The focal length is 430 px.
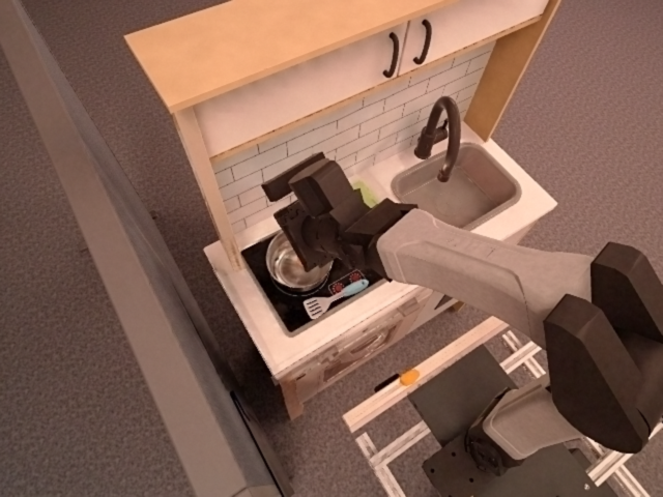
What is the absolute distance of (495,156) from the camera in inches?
37.01

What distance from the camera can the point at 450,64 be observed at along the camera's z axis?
783mm

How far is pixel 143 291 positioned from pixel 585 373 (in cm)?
42.3

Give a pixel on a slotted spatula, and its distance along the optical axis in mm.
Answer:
(349, 290), 764 mm

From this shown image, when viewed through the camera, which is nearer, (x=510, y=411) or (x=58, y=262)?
(x=510, y=411)

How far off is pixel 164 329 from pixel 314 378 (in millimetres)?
513

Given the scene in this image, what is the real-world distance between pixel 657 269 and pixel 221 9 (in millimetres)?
1724

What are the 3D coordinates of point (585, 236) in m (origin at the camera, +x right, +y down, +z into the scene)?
(0.947, -0.044, 1.609)

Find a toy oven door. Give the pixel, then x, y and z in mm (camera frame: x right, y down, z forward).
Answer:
(377,341), at (95, 191, 888)

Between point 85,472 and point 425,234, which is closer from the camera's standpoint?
point 425,234

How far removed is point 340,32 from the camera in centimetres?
44.8

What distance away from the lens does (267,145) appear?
677 mm

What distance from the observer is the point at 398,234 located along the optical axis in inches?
16.62

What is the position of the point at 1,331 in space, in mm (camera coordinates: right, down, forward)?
(-1038, 262, 1359)

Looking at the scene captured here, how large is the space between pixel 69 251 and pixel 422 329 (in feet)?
4.052

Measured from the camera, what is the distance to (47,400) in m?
1.269

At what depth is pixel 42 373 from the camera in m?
1.305

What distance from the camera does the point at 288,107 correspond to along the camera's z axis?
544 millimetres

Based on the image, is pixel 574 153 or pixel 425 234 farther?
pixel 574 153
